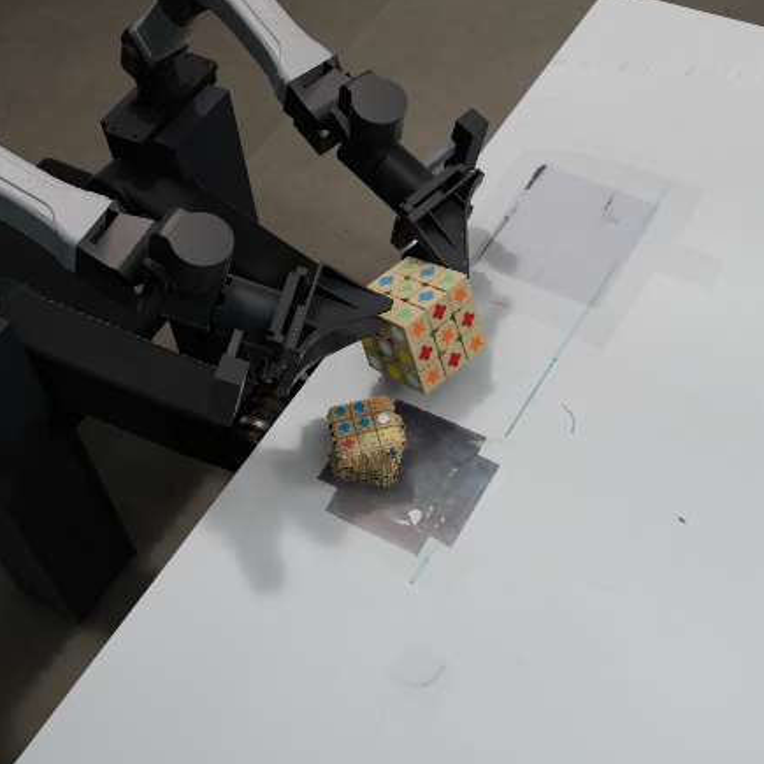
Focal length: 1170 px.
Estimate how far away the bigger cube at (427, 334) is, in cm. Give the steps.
True size ≈ 12.4 cm
Edge pixels: (381, 276), (457, 370)
Size in pixels = sqrt((457 - 381)^2 + (370 - 276)^2) = 121 px
Depth = focal length * true size / size in pixels = 1170 * 12.4 / 121 = 119.9 cm
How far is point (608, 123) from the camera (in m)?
1.454
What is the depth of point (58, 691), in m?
1.885
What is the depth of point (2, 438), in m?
1.594
